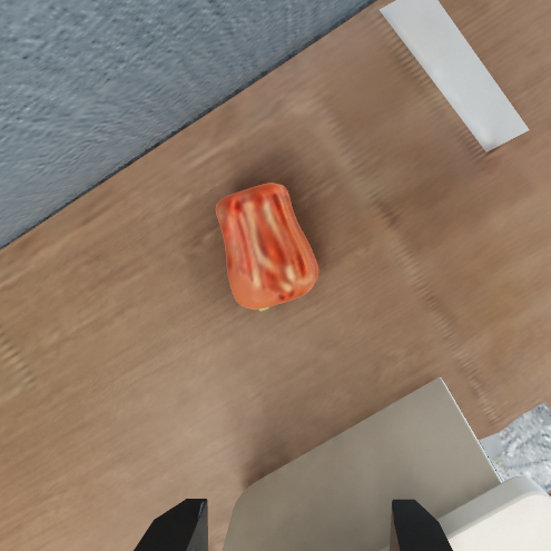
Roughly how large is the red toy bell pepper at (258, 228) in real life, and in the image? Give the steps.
Real span ≈ 5.5 cm
Edge pixels: (245, 189), (283, 302)
Span in the image = √((283 - 245)² + (302 - 189)²) = 119 px
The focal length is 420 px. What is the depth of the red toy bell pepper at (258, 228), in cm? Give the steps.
Distance = focal length · real span / span in the image = 420 · 5.5 / 119 = 19.4 cm
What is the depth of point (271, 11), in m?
0.16
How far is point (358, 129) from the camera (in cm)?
22.3
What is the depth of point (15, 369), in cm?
23.8
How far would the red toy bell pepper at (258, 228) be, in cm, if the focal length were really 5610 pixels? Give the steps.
Distance = focal length · real span / span in the image = 5610 · 5.5 / 119 = 259.3 cm
